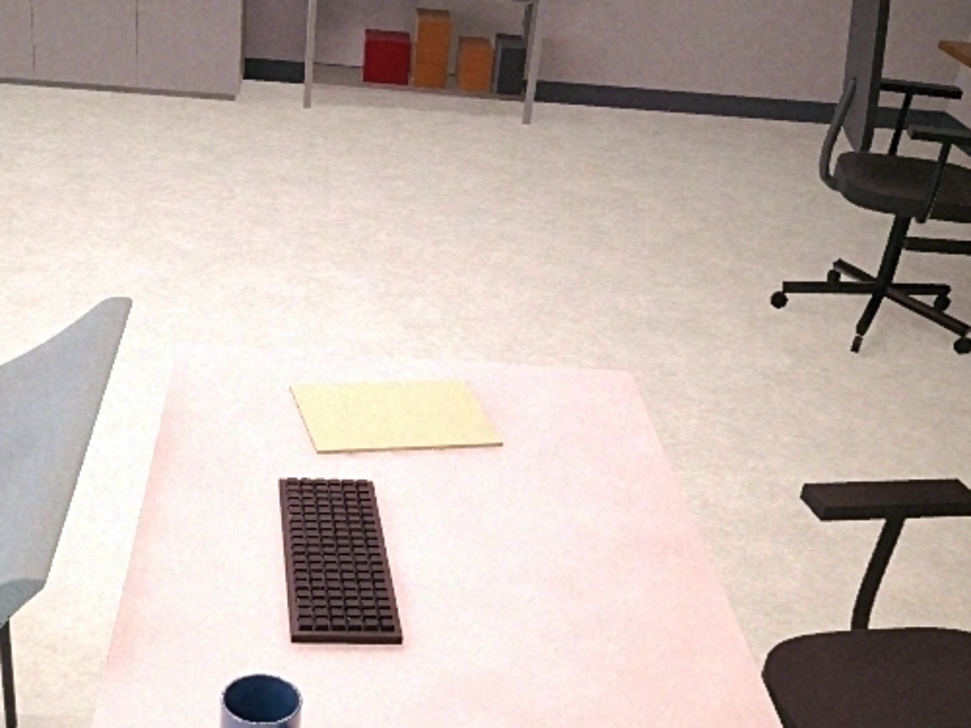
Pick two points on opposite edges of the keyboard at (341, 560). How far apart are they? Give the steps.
True span ≈ 13.3 cm
Edge pixels: (283, 565), (388, 557)
Span in pixels = √((388 − 283)² + (565 − 557)²) = 105 px
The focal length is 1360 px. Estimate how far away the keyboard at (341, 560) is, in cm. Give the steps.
Depth = focal length × true span ÷ span in pixels = 1360 × 13.3 ÷ 105 = 172.3 cm
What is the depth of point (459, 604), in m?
1.645
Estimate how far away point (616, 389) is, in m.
2.193
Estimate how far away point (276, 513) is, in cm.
178.9
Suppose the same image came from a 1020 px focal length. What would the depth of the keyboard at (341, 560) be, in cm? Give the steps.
Depth = focal length × true span ÷ span in pixels = 1020 × 13.3 ÷ 105 = 129.2 cm
